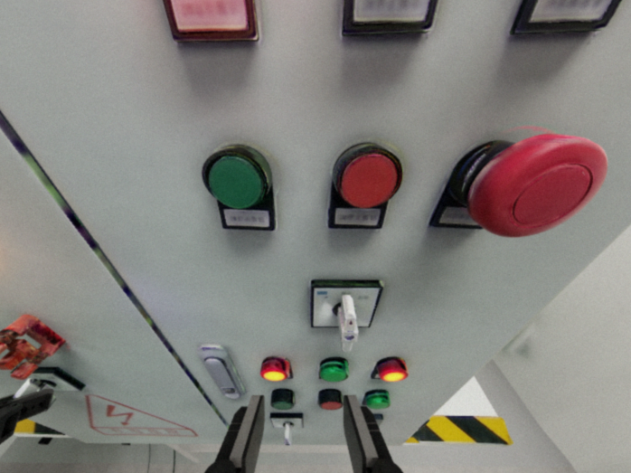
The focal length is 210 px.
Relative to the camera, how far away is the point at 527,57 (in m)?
0.09

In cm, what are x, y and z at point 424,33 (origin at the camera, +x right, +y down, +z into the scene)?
(4.0, -7.6, 8.2)

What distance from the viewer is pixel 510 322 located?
0.19 m

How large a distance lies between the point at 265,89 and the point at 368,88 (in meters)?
0.04

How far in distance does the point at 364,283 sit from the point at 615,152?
0.14m

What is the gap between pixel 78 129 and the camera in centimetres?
9.2

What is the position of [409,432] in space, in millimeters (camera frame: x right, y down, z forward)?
(171, 362, 376)

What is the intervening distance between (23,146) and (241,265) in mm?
125

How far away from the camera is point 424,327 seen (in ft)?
0.62

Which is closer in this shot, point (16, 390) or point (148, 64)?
point (148, 64)

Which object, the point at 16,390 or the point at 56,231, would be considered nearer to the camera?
the point at 56,231

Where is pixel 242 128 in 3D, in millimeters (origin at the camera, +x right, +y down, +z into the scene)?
(-34, -50, 96)

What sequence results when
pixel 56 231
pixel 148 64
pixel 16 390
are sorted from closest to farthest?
pixel 148 64 < pixel 56 231 < pixel 16 390

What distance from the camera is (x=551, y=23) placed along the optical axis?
82 mm

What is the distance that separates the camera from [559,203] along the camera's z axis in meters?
0.08

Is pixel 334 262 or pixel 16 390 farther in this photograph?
pixel 16 390

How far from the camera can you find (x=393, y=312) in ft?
0.58

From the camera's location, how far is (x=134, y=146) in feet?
0.32

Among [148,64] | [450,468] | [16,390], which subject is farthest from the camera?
[450,468]

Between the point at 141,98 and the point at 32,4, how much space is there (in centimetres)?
3.8

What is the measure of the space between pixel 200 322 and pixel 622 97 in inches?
11.13

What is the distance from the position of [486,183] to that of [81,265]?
0.24 meters

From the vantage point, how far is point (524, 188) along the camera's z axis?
81 mm
